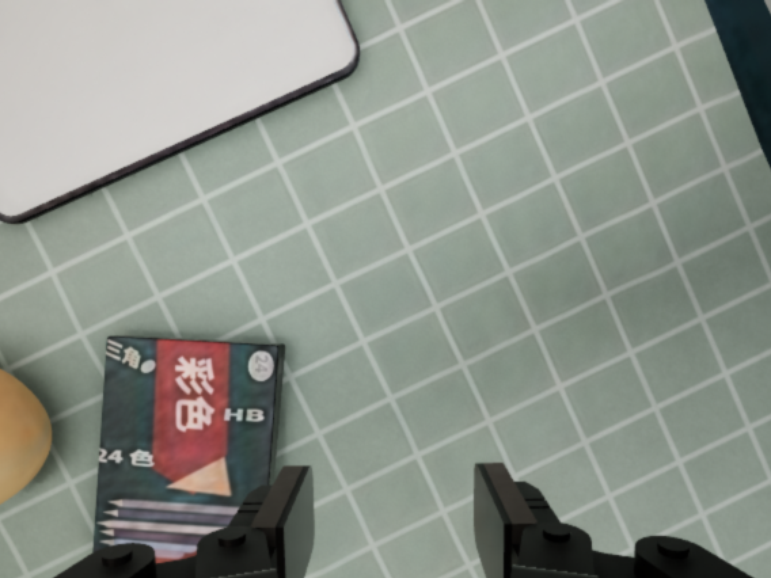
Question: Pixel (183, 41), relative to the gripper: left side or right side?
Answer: Left.

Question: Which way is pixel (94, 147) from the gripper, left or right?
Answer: Left.

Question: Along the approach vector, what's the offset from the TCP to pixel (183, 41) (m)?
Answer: About 0.201 m.

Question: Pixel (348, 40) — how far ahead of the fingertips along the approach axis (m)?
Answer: About 0.203 m.

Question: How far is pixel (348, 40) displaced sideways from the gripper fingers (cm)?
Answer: 2.4 cm left.

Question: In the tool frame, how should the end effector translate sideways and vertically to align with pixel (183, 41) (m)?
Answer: 0.113 m left / 0.175 m up.

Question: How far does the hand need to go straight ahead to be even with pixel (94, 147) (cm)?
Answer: About 19.5 cm.

